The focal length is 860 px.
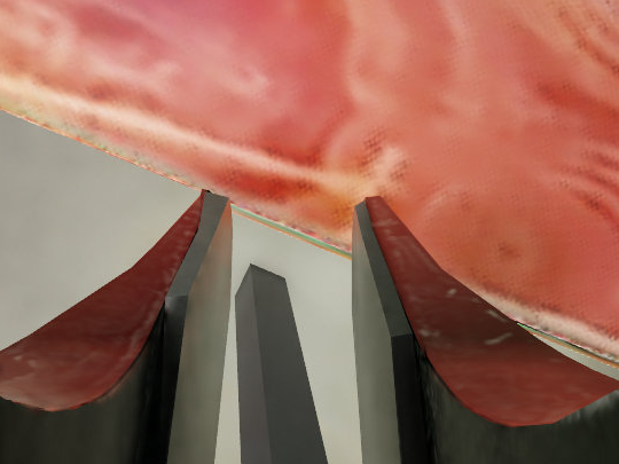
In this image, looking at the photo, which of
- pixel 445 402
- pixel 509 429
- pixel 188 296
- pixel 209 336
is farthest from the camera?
pixel 209 336

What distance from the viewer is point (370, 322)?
11.4cm

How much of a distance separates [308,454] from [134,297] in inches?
18.69

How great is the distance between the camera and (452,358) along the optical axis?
8.2cm

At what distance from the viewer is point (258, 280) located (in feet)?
2.90

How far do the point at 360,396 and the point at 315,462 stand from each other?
429 mm

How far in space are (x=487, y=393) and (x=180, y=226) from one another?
2.57 inches

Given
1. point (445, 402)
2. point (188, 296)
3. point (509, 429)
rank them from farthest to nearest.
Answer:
1. point (188, 296)
2. point (445, 402)
3. point (509, 429)

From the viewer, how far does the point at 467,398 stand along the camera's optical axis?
6.9 centimetres

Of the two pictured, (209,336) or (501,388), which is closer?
(501,388)

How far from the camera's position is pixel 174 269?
10.7 centimetres

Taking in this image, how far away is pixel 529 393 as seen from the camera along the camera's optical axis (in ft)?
0.23

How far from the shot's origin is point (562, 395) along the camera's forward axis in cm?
7.0

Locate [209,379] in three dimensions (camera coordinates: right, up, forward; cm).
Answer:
(-1.4, -2.1, 12.2)

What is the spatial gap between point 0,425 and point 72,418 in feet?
0.05

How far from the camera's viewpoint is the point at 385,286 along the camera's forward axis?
102mm

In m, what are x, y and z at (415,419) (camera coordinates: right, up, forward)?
(0.011, -0.019, 0.086)

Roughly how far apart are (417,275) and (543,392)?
3.6cm

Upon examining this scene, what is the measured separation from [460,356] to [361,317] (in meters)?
0.05

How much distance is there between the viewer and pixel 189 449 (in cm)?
10.3

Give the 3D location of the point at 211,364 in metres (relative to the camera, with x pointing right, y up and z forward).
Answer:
(-0.014, -0.019, 0.124)

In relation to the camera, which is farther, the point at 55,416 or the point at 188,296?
the point at 188,296

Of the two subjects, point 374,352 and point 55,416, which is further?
point 374,352
